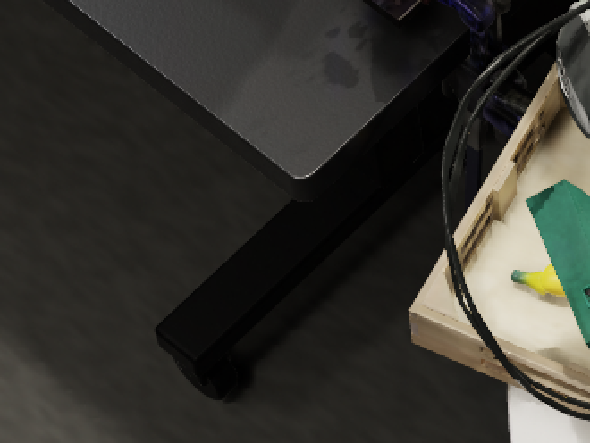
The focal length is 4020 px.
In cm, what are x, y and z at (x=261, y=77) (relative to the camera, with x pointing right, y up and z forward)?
(-2.7, 11.8, 329.7)

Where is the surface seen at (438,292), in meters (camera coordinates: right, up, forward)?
(0.112, -0.055, 3.123)

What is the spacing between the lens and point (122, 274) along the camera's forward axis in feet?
13.38

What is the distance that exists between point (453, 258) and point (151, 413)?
3.987 ft

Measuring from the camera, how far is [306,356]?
401.6 cm

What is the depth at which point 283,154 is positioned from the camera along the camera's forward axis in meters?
3.26

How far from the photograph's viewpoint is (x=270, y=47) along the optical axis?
130.38 inches

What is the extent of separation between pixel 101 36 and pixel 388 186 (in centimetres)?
68.5

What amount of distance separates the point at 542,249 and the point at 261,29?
0.32 m

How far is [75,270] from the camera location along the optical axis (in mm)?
4086

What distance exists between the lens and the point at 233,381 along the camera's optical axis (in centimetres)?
396.1

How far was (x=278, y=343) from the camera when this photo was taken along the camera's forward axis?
402.5cm

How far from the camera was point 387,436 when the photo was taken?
13.002 ft

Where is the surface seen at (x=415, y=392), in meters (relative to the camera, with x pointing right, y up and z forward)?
(0.120, -0.170, 3.986)

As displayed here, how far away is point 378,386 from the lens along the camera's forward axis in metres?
3.99
